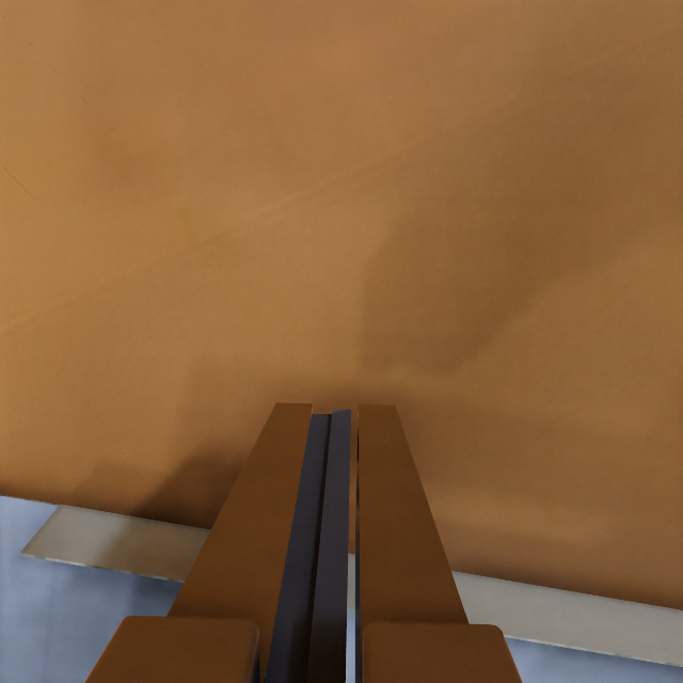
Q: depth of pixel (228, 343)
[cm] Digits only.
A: 10.1
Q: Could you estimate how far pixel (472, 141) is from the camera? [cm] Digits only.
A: 9.4
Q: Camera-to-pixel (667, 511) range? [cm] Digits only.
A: 10.6
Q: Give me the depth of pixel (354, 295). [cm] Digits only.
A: 9.9
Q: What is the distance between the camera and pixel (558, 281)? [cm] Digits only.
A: 9.8
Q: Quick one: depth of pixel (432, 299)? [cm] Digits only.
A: 9.9
